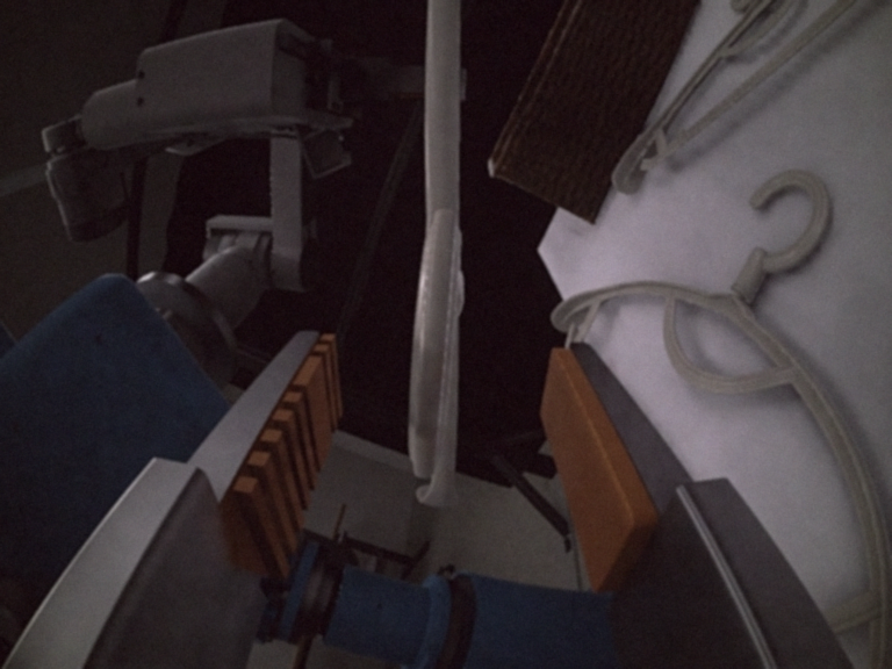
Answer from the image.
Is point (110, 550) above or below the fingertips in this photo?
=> below
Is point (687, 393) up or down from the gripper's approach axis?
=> down
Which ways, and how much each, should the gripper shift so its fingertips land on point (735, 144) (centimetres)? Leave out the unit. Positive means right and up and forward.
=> [+20.3, +6.7, +19.3]
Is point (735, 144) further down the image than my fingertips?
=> no
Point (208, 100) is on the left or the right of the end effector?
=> left
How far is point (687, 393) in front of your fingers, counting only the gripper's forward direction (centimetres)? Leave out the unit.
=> 11.4
